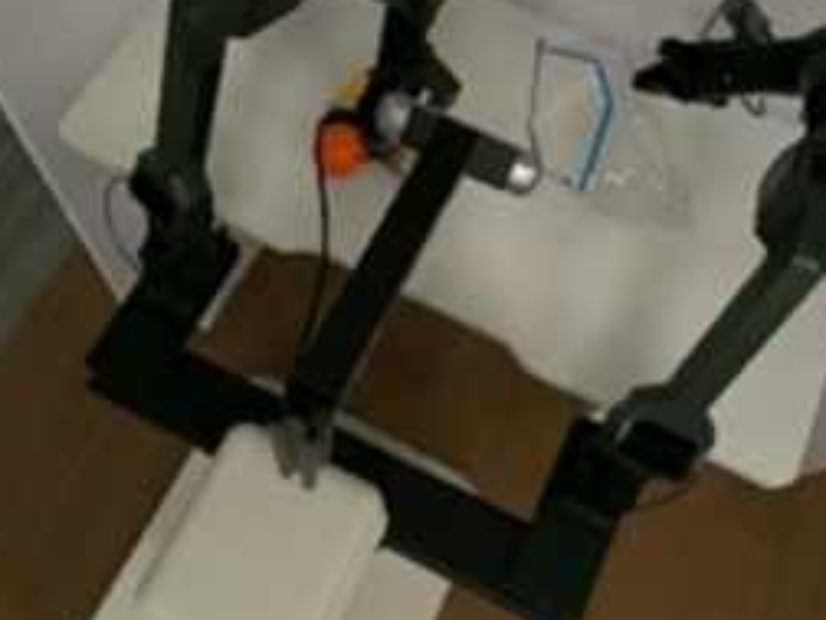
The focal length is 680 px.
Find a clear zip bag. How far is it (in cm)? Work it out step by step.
Location: (630, 152)
Edge pixels: (570, 43), (629, 229)
Size in the image = √((629 − 570)² + (229 − 43)²) = 195 px
Real size ≈ 27.6 cm
Distance from the camera = focal length × real size / size in the image = 680 × 27.6 / 195 = 96.2 cm
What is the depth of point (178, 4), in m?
0.596
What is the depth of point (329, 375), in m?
0.389
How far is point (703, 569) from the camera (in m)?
1.642
